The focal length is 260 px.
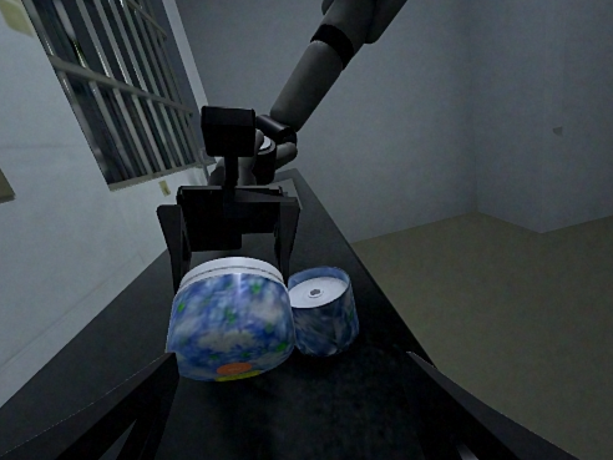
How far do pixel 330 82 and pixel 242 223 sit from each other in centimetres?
24.7

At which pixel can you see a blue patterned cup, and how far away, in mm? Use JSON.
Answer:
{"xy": [322, 333], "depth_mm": 291}

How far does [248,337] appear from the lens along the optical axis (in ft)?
0.506

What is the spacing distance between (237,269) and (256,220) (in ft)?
0.374

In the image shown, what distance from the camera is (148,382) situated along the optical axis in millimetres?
83

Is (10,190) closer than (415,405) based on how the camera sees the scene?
No

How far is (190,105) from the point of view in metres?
1.650

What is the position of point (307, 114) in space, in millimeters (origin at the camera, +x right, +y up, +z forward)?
(-2, 169, 376)

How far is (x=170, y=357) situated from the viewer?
0.097m

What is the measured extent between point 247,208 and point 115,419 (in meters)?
0.189

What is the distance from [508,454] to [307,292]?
27.6 cm

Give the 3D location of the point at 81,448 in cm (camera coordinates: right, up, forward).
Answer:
(-5.1, -4.9, 5.8)

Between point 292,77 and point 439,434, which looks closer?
point 439,434

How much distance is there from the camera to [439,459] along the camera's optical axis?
0.086 metres

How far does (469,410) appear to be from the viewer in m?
0.072

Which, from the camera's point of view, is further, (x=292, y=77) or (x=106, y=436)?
(x=292, y=77)

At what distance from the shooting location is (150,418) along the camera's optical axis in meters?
0.088

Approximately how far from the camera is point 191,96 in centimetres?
163.5
